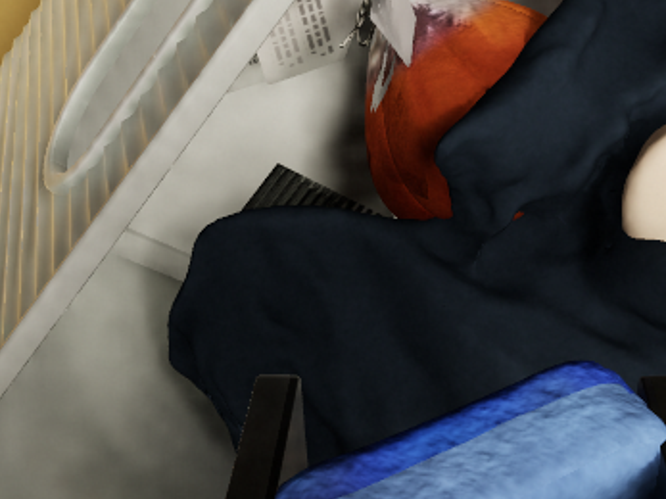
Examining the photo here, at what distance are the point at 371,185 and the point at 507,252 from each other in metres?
0.084

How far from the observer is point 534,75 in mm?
275

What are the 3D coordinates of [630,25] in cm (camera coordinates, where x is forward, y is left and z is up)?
(29.7, -8.8, 6.6)

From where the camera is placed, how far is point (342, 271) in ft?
1.013

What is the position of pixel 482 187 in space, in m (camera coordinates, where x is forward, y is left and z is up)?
(0.290, -0.042, 0.018)

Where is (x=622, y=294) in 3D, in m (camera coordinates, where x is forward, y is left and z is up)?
(0.277, -0.080, -0.012)

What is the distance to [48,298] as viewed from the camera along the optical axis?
0.598ft

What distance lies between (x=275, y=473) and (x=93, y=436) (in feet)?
0.565

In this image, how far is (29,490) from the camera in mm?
273

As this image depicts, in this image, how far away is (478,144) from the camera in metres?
0.274

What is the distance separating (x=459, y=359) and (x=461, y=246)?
0.126 ft

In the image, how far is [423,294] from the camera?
29.3 cm

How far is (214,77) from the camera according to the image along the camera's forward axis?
16.4 centimetres

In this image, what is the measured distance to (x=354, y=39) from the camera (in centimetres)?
34.2

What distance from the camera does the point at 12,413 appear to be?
0.289 metres

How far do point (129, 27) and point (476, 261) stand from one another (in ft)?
0.420

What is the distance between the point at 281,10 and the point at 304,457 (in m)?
0.071
